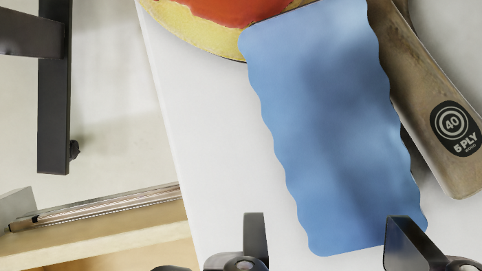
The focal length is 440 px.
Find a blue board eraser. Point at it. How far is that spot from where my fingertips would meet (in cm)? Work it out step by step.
Where the fingertips would meet: at (322, 236), depth: about 16.8 cm
Blue board eraser: at (348, 92), depth: about 17.3 cm
Ahead = object depth - fingertip depth = 17.3 - 16.8 = 0.5 cm
Right of the fingertips: about 1.1 cm
Down from the fingertips: about -5.5 cm
Total distance = sqrt(ahead^2 + right^2 + down^2) = sqrt(0.5^2 + 1.1^2 + (-5.5)^2) = 5.6 cm
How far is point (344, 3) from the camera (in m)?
0.164
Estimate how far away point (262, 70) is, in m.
0.177
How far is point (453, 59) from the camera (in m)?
0.204
